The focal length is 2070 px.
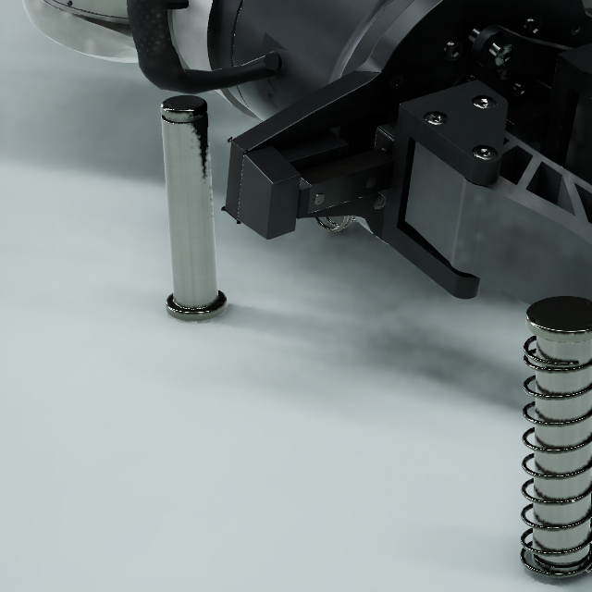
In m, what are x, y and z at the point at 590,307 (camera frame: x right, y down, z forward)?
(0.058, 0.002, 0.411)

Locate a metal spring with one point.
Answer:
(548, 554)

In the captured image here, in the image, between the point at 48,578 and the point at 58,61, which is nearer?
the point at 48,578

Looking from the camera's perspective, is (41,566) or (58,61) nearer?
(41,566)

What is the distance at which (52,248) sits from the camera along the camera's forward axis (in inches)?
23.15

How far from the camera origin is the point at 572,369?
408mm

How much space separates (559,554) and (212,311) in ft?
0.484

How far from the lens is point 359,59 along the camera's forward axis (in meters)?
0.500

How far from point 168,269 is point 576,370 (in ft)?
0.622

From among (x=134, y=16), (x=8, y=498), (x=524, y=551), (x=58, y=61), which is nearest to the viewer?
(x=524, y=551)

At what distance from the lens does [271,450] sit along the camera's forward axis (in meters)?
0.483

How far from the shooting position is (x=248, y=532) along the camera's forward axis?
1.482 feet

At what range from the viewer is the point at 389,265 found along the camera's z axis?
1.871 ft

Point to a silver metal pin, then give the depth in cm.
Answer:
(203, 297), 54.3 cm

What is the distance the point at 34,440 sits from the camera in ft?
1.609

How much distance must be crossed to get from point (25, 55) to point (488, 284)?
246mm

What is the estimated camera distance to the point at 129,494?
467mm

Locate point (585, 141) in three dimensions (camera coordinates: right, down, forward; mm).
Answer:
(72, -38, 516)
